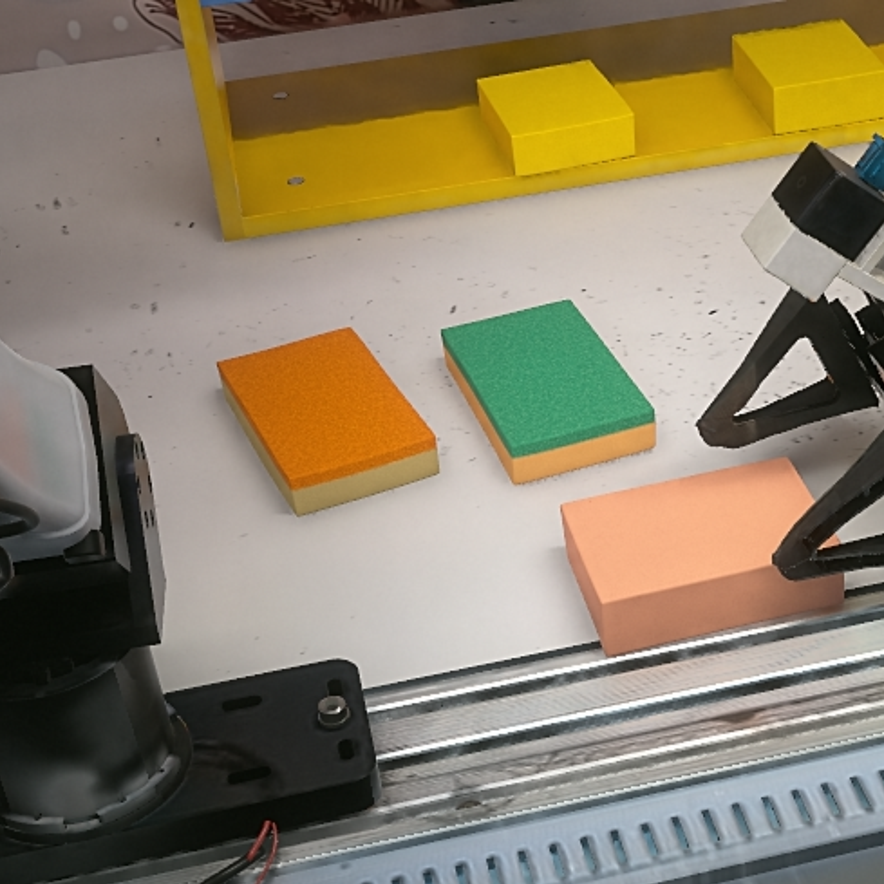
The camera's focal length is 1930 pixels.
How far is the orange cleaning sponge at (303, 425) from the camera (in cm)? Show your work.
True span ≈ 7.4 cm
Edges: (249, 441), (404, 397)
Apparent span = sqrt((404 - 249)^2 + (441 - 397)^2) = 161 px
Depth = focal length * true span / apparent span = 1930 * 7.4 / 161 = 88.7 cm
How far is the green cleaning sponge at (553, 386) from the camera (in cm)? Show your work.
True span ≈ 7.3 cm
Edges: (472, 409), (623, 368)
Apparent span = sqrt((623 - 472)^2 + (409 - 368)^2) = 156 px
Depth = focal length * true span / apparent span = 1930 * 7.3 / 156 = 90.3 cm
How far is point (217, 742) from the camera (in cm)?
68.5
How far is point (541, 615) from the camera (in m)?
0.781
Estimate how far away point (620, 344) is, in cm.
95.1
